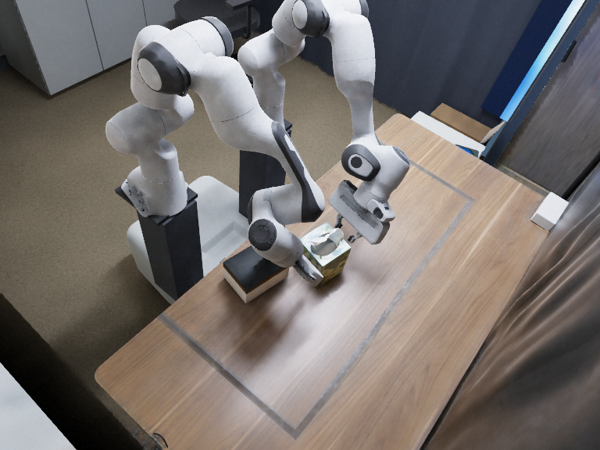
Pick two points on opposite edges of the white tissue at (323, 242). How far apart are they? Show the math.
True span ≈ 10.4 cm
Edge pixels: (310, 249), (343, 233)
Span in pixels = √((343 − 310)² + (249 − 233)²) = 37 px
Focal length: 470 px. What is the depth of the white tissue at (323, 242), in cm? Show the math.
Depth = focal length × true span / span in pixels = 470 × 10.4 / 37 = 132.1 cm
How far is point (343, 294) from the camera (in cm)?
139.7
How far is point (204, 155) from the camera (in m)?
2.898
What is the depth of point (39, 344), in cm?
208.0
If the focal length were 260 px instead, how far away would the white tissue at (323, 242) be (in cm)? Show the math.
Depth = focal length × true span / span in pixels = 260 × 10.4 / 37 = 73.1 cm
